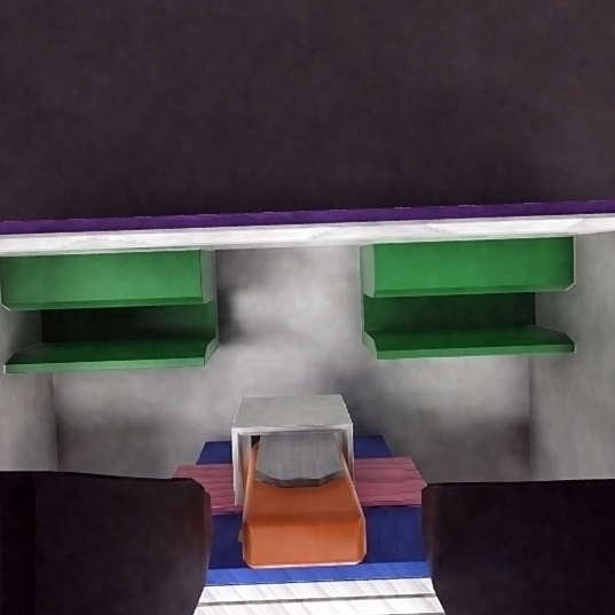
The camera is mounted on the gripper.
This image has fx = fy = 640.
Between the orange block at (308,482) and the surface at (269,194), the one that comes first in depth is the orange block at (308,482).
The vector from the surface at (463,141) to the orange block at (308,482) has a length of 13.8 centimeters.
In this image, the depth of the surface at (312,568) is roughly 12.8 centimeters.
In the depth comparison of the surface at (463,141) and the surface at (393,538), the closer one is the surface at (393,538).
The distance between the lens and the surface at (315,612) is 12.9 centimeters.
